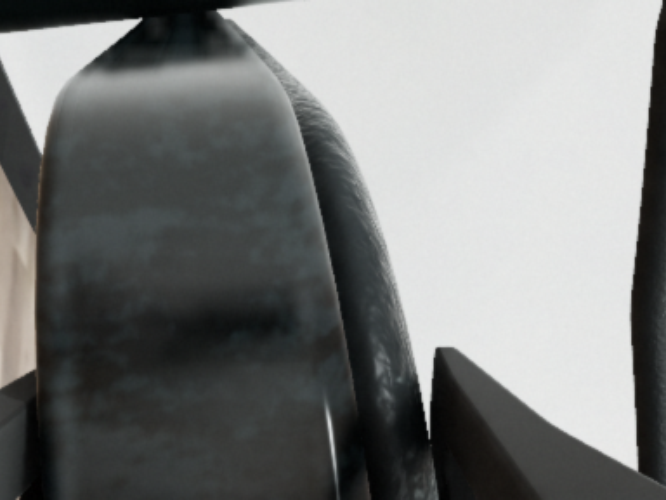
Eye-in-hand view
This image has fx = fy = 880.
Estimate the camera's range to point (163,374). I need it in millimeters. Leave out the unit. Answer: 97
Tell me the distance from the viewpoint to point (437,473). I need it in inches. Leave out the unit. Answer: 4.7
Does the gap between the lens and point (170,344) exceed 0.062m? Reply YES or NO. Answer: YES.
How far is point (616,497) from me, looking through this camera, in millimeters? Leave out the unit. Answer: 73
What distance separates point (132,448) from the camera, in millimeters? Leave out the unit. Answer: 95
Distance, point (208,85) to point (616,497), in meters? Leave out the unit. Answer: 0.084
